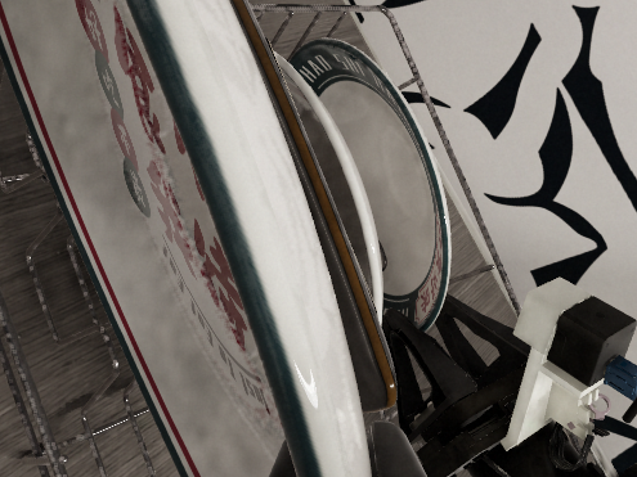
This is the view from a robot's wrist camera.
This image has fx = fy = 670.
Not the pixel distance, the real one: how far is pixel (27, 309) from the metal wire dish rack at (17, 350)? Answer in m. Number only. 0.130
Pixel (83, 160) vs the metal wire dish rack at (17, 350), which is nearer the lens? pixel (83, 160)
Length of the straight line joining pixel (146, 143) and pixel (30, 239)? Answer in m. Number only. 0.267
